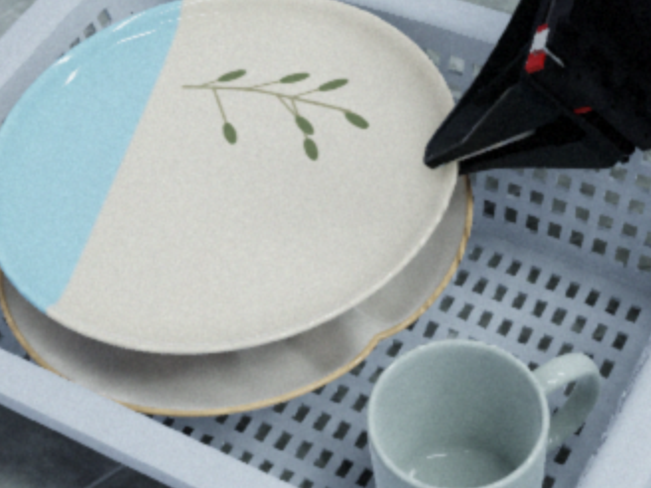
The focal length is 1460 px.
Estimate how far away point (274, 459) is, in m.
0.669
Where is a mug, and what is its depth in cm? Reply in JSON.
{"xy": [471, 465], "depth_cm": 64.6}
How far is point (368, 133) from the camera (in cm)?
63.7
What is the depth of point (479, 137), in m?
0.580
